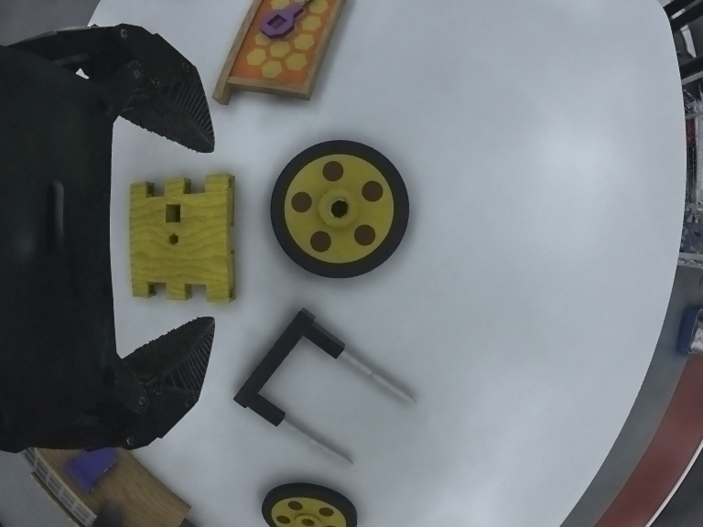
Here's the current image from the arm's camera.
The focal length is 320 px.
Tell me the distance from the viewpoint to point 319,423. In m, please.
around 0.208 m

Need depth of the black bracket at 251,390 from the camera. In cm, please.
around 19.6 cm

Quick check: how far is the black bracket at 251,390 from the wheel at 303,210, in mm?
around 122 mm

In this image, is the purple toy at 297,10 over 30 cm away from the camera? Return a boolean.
false

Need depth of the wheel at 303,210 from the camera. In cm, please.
around 18.0 cm

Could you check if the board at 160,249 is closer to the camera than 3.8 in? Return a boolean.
false

